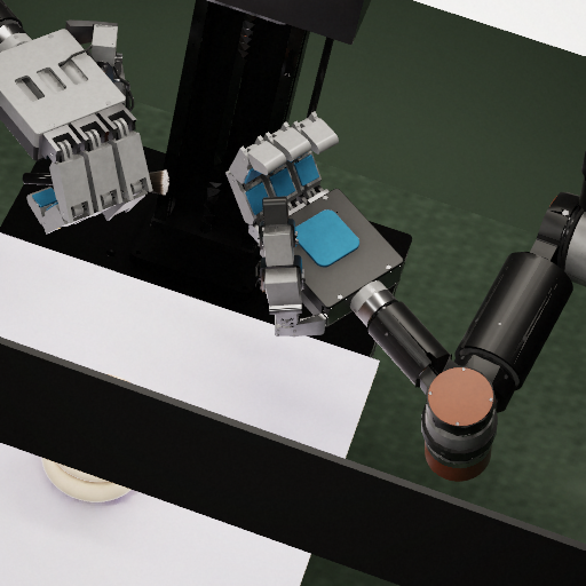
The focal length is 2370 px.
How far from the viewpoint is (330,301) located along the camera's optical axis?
7.820 ft

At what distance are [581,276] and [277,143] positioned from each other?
0.351 m

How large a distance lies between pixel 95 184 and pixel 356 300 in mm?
311

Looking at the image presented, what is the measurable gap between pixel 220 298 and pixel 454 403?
815mm

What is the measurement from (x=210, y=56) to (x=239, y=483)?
6.841 ft

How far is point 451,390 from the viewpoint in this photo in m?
2.346

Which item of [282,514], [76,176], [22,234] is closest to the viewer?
[282,514]

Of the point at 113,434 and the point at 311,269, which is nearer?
the point at 113,434

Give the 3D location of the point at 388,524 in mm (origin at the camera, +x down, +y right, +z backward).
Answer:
(87, 36, -887)

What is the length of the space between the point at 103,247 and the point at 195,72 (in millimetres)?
322

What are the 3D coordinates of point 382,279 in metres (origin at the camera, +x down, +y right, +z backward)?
(-0.013, 0.091, -2.413)

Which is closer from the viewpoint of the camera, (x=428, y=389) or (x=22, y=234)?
(x=428, y=389)

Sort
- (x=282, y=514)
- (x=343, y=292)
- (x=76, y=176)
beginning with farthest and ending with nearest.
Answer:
(x=343, y=292) > (x=76, y=176) > (x=282, y=514)

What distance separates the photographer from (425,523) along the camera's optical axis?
886 mm

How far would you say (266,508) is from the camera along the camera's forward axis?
0.891 m

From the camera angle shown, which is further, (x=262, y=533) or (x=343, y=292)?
(x=343, y=292)

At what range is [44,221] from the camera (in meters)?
2.300

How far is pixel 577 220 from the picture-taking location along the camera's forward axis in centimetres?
245.8

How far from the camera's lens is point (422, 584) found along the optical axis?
886 mm

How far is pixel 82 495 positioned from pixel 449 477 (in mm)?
374

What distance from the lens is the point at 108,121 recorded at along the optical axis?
224.3 centimetres

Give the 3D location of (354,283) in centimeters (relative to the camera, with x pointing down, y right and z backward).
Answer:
(-1.0, 6.2, -239.7)

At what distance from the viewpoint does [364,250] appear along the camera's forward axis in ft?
7.938
